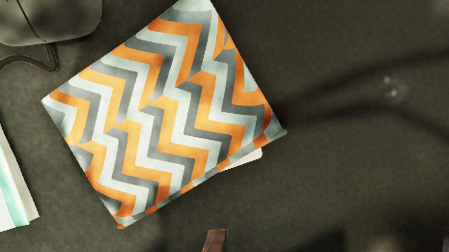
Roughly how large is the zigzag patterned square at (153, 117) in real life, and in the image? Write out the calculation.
True size ~ 9.9 cm
Edges: (78, 163), (244, 62)
Size in the image = sqrt((244 - 78)**2 + (163 - 62)**2) = 194 px
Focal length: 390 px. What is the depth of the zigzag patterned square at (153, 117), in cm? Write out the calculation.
Depth = focal length * true size / size in the image = 390 * 9.9 / 194 = 19.9 cm
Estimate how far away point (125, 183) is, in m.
0.197
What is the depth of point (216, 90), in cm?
18.7
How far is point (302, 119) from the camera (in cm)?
20.2
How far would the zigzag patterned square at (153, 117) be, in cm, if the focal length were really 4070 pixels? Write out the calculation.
Depth = focal length * true size / size in the image = 4070 * 9.9 / 194 = 207.7 cm
